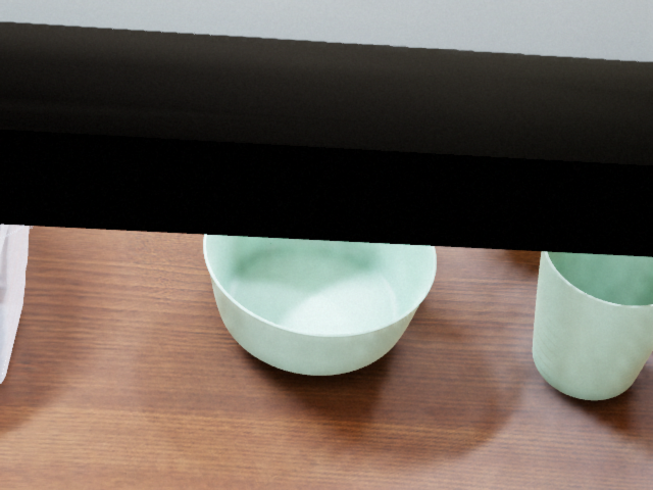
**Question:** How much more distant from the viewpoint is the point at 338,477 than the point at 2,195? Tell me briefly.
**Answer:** 41.4 cm, approximately.

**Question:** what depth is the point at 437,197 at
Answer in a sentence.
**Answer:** The camera is 42.0 cm from the point at 437,197.

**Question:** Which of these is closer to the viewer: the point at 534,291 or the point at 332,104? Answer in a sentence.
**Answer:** The closer one is the point at 332,104.

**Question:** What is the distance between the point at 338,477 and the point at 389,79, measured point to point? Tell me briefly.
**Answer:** roughly 42.8 cm

